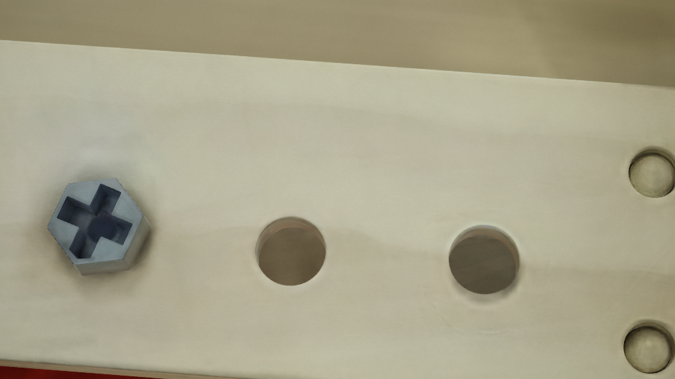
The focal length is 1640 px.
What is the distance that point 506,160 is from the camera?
0.347 metres

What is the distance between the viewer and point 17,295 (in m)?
0.342

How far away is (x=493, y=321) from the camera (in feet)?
1.110

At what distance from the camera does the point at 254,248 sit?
0.344 m

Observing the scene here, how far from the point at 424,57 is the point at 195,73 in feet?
0.455

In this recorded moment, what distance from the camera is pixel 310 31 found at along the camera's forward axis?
19.03 inches

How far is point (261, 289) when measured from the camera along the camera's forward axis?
1.119 ft

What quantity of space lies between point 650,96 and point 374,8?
150 mm

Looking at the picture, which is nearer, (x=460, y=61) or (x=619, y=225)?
(x=619, y=225)

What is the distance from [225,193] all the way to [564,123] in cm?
7.4

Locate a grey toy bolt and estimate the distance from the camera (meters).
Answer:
[87, 216], 0.344 meters

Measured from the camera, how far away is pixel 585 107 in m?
0.350

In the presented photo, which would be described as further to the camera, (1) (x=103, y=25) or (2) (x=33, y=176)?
(1) (x=103, y=25)

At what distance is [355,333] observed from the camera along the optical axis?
33.8 centimetres

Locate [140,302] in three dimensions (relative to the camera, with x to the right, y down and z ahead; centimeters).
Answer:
(-4.1, 2.4, 34.1)

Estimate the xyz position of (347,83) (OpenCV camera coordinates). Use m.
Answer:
(0.002, -0.023, 0.353)
